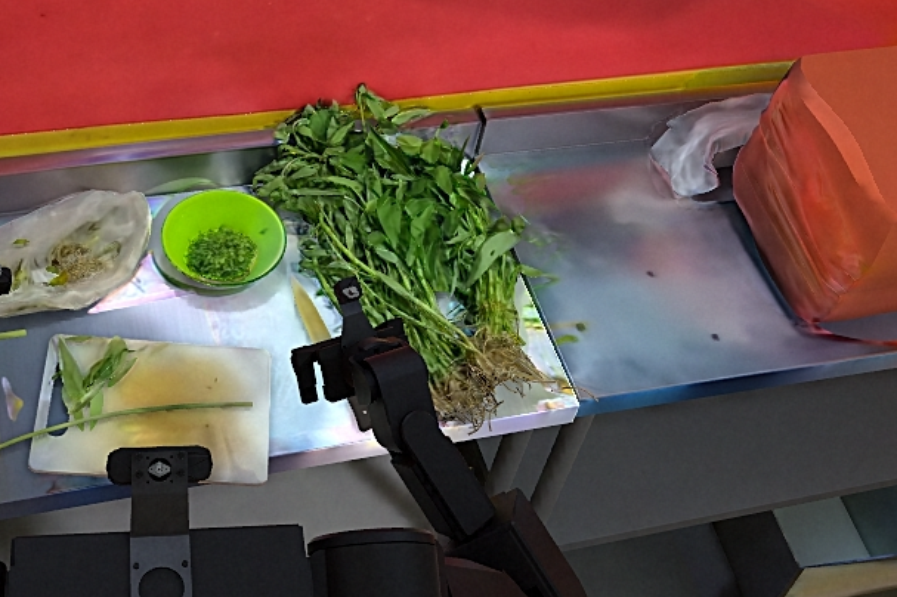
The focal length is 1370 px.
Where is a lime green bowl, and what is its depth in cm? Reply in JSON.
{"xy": [178, 244], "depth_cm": 200.0}
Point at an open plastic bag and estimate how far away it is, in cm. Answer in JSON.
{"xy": [43, 282], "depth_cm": 195.3}
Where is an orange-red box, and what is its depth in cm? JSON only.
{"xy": [857, 195], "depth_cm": 187.4}
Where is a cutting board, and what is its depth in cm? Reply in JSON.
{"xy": [197, 373], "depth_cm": 186.2}
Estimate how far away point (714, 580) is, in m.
2.668
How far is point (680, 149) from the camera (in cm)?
221.8
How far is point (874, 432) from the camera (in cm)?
257.1
